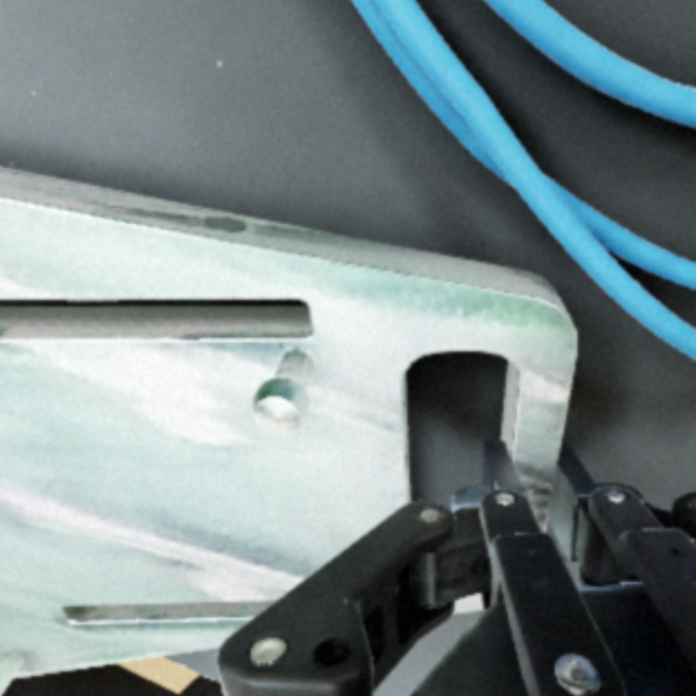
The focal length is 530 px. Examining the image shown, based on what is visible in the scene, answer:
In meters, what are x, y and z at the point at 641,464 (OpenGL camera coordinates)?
(0.103, -0.041, -0.166)

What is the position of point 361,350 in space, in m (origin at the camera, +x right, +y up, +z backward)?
(0.005, -0.003, -0.134)

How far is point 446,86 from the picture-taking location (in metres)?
0.119

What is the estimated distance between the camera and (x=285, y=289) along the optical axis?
13.0 cm

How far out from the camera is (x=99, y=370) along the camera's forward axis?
0.477 ft

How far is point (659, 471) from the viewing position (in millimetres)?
166

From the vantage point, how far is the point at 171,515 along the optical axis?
165 mm

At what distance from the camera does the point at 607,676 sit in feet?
0.187

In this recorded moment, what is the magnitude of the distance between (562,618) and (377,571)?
0.036 metres

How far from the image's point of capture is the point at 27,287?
0.453ft

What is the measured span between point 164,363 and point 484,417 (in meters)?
0.092

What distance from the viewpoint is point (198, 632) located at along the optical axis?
190mm

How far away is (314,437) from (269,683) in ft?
0.259

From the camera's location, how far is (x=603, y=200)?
0.135m

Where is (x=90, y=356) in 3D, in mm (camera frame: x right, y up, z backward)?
(-59, -6, -144)
